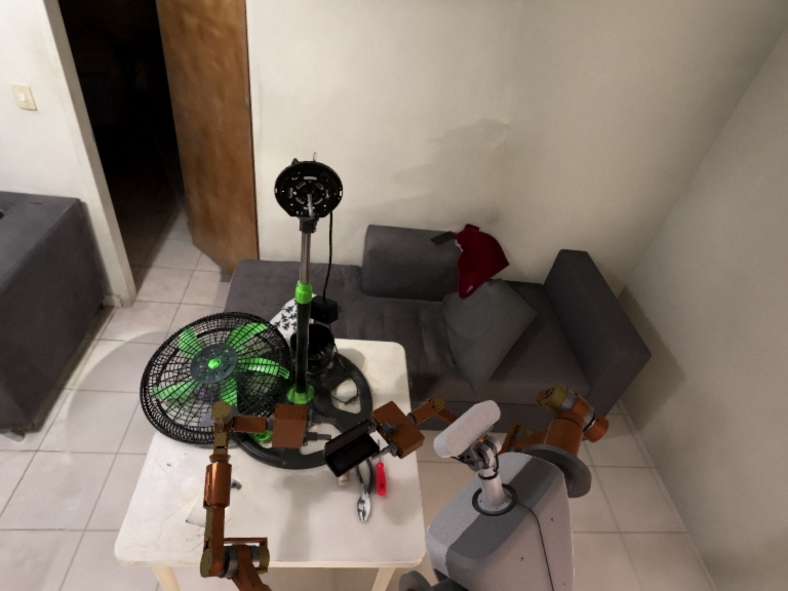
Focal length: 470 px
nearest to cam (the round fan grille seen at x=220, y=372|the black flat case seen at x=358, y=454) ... the black flat case
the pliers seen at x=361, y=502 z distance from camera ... 1.4 m
